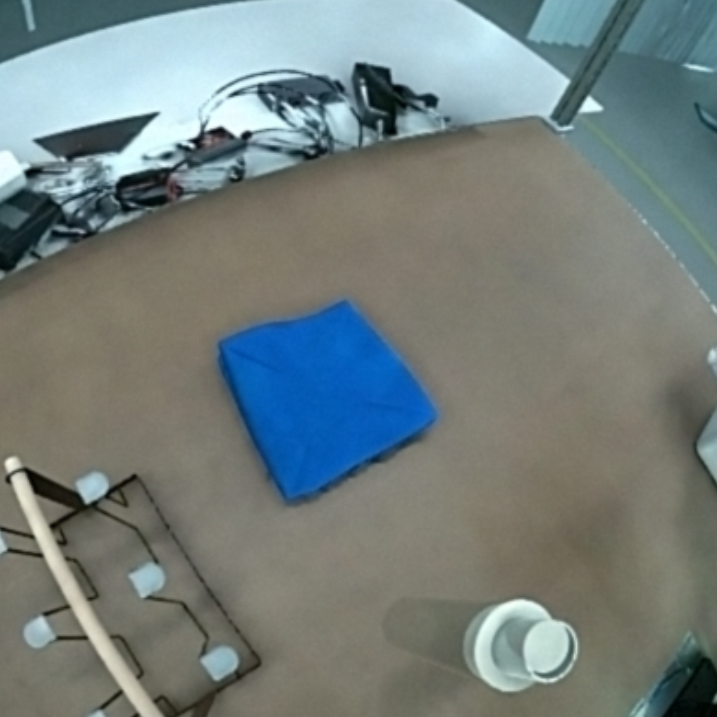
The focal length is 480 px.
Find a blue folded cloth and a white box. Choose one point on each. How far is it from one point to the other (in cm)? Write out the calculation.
Blue folded cloth: at (328, 423), depth ≈ 49.5 cm
White box: at (2, 170), depth ≈ 52.8 cm
Difference across the image ≈ 59.7 cm
Depth difference = 52.8 - 49.5 = 3.3 cm
Straight-line distance = sqrt(difference across the image^2 + depth difference^2) = sqrt(59.7^2 + 3.3^2) = 59.8 cm
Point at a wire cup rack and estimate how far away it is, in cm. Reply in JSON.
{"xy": [50, 489], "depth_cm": 33.0}
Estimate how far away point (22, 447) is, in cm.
43.6
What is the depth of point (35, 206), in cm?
54.2
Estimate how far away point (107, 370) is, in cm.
49.7
